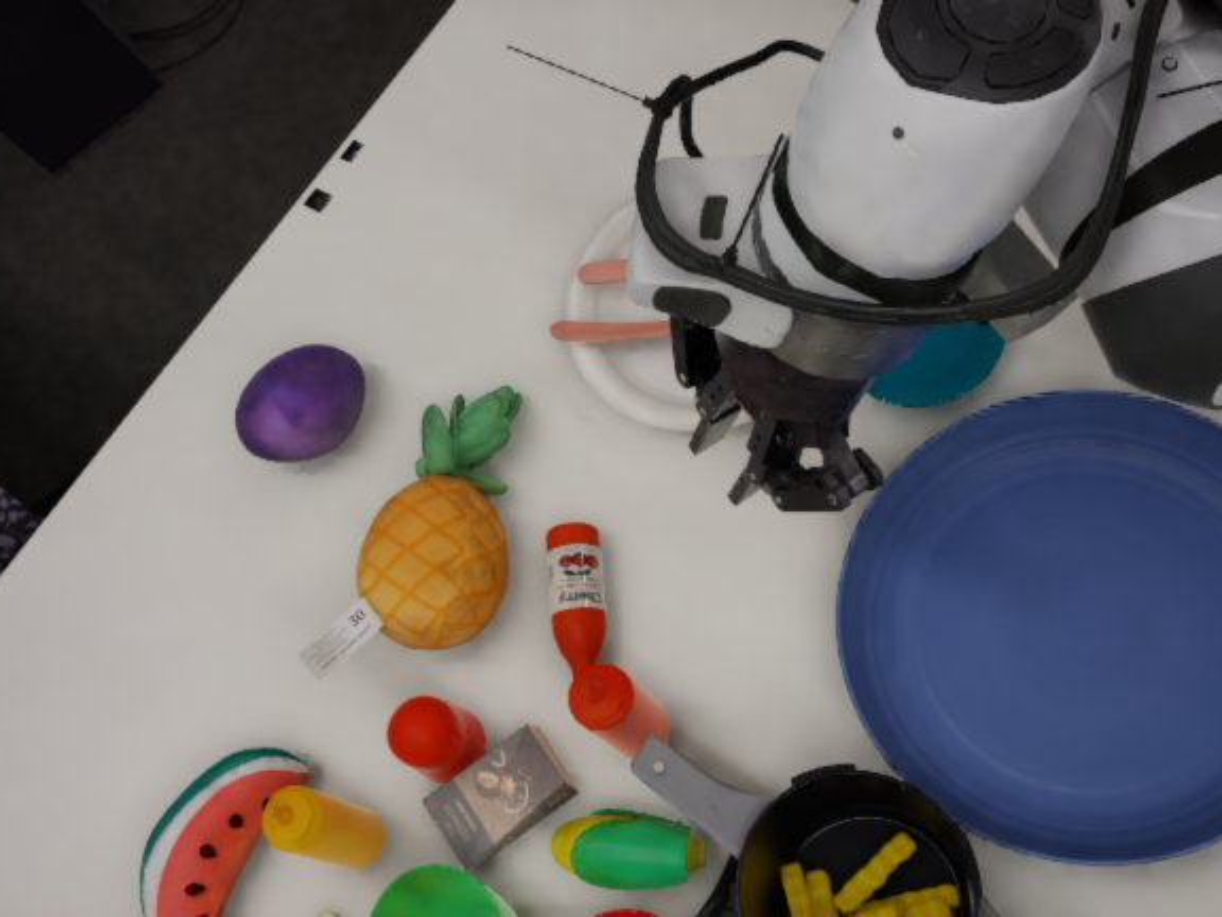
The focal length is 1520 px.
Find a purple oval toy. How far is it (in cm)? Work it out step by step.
Location: (312, 398)
Edge pixels: (237, 403), (362, 403)
Span in the image = 362 - 237 = 125 px
Real span ≈ 7.8 cm
Distance from the camera = focal length · real span / span in the image = 1520 · 7.8 / 125 = 94.8 cm
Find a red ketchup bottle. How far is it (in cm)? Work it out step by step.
Location: (614, 722)
Edge pixels: (596, 735), (640, 686)
Span in the image = √((640 - 596)² + (735 - 686)²) = 66 px
Real span ≈ 3.4 cm
Distance from the camera = focal length · real span / span in the image = 1520 · 3.4 / 66 = 78.3 cm
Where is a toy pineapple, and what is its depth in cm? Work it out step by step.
Location: (421, 542)
Edge pixels: (376, 513), (506, 581)
Span in the image = √((506 - 376)² + (581 - 513)²) = 147 px
Real span ≈ 8.6 cm
Distance from the camera = focal length · real span / span in the image = 1520 · 8.6 / 147 = 88.9 cm
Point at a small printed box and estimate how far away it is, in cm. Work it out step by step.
Location: (474, 797)
Edge pixels: (445, 836), (556, 755)
Span in the image = √((556 - 445)² + (836 - 755)²) = 137 px
Real span ≈ 7.7 cm
Distance from the camera = focal length · real span / span in the image = 1520 · 7.7 / 137 = 85.4 cm
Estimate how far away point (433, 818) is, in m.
0.856
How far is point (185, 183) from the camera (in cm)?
211.6
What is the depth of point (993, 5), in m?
0.480
